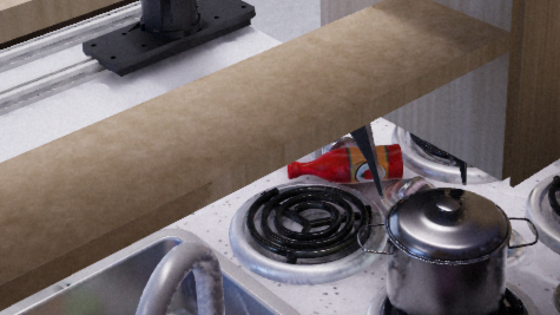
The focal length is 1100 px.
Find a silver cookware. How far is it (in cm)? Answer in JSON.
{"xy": [466, 228], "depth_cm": 79.1}
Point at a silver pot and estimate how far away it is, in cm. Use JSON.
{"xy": [445, 300], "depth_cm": 78.8}
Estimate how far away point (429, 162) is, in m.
1.02
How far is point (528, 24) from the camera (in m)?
0.57
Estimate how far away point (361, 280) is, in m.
0.89
